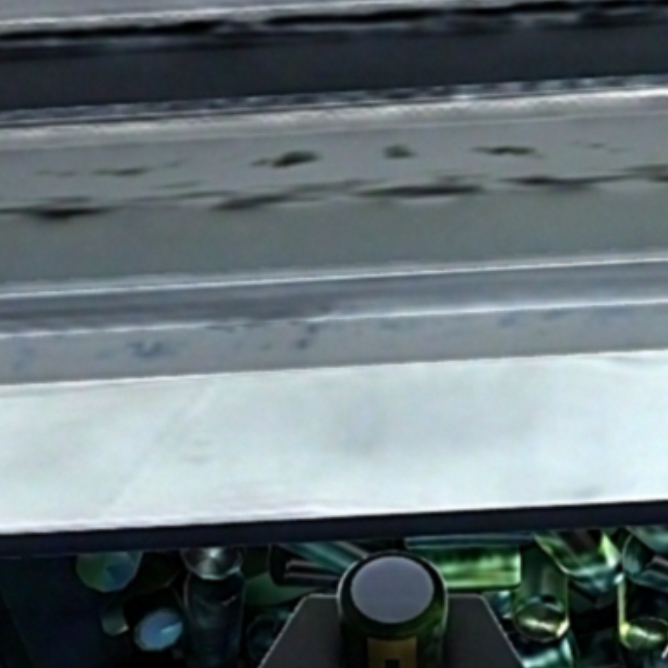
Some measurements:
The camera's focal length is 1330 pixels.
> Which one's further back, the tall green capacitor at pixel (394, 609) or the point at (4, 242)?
The point at (4, 242) is deeper.
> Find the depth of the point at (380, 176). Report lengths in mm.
I'd estimate 145 mm.
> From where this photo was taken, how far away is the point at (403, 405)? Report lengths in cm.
That's 12.8 cm.
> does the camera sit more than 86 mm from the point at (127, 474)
Yep
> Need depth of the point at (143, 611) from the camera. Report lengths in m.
About 0.218 m from the camera.
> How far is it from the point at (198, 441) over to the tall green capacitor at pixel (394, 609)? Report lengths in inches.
Just about 1.1 in.
